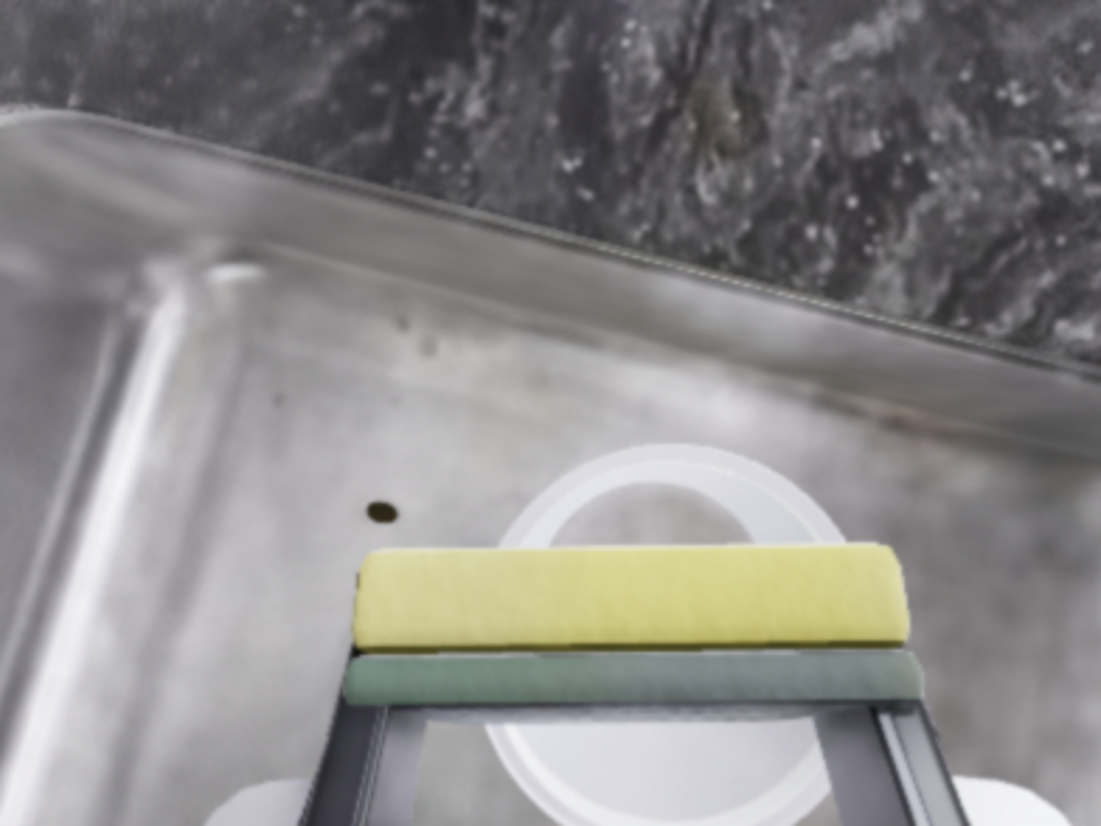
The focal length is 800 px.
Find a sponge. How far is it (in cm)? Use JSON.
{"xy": [748, 630], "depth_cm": 9.6}
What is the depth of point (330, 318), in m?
0.307
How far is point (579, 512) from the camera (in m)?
0.305
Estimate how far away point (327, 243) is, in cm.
24.9
